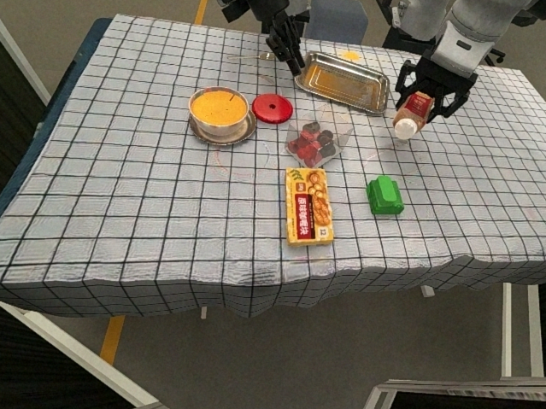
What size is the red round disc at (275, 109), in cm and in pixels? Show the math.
Physical size ≈ 9.9 cm
Opposite edges: (251, 109), (293, 109)
Size in the image = 293 - 251 = 42 px
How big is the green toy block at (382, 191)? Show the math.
Physical size ≈ 8.0 cm
Opposite edges: (379, 175), (388, 214)
Size in the image = √((388 - 379)² + (214 - 175)²) = 40 px
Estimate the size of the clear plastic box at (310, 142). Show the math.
Physical size ≈ 13.4 cm
Opposite edges: (294, 158), (339, 114)
Size in the image = √((339 - 294)² + (158 - 114)²) = 63 px
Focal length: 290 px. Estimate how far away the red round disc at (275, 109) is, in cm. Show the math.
Depth = focal length × physical size / size in the image = 290 × 9.9 / 42 = 68.4 cm
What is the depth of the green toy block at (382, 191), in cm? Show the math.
Depth = focal length × physical size / size in the image = 290 × 8.0 / 40 = 58.0 cm
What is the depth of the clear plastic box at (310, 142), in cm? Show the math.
Depth = focal length × physical size / size in the image = 290 × 13.4 / 63 = 61.7 cm
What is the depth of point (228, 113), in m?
0.590
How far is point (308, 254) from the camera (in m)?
0.503
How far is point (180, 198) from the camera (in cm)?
51.1
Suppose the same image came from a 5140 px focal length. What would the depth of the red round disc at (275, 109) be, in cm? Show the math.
Depth = focal length × physical size / size in the image = 5140 × 9.9 / 42 = 1211.6 cm
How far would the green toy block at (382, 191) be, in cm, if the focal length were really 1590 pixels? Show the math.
Depth = focal length × physical size / size in the image = 1590 × 8.0 / 40 = 318.0 cm
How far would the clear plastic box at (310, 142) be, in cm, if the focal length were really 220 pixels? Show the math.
Depth = focal length × physical size / size in the image = 220 × 13.4 / 63 = 46.8 cm
